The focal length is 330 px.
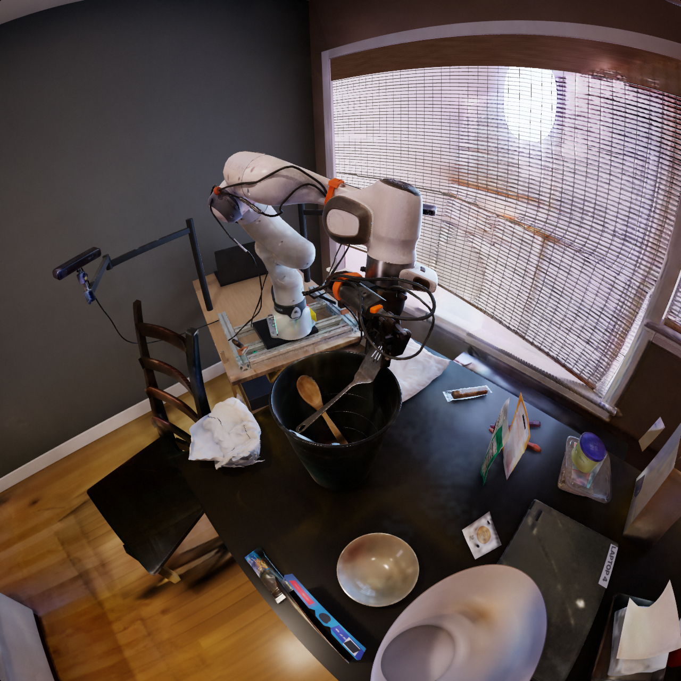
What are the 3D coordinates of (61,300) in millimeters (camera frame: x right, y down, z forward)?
(-1494, -213, 1330)

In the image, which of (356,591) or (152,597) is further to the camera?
(152,597)

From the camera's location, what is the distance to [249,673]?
2.597 feet

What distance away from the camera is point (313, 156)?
2025mm

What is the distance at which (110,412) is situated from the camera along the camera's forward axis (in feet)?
5.829

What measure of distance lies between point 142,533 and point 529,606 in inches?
46.49

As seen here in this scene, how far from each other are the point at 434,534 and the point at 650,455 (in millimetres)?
1359

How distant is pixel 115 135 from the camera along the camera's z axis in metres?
1.169

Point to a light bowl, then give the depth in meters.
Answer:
(387,556), 0.608 meters

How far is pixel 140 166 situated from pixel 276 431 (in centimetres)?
151.1

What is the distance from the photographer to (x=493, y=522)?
659mm

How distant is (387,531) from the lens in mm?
674

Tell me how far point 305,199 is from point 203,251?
4.580 ft

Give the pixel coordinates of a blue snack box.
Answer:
(330, 624)

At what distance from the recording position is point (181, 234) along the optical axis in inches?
50.24

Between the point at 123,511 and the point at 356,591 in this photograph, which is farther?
the point at 123,511

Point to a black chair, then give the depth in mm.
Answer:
(142, 511), 970 mm

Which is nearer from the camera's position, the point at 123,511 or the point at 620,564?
the point at 620,564

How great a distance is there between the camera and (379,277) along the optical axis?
530 millimetres

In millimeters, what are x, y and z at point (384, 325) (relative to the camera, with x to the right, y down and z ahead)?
(83, -27, 614)

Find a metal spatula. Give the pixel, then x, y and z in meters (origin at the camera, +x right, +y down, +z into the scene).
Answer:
(364, 370), at (0.050, 0.064, 0.698)
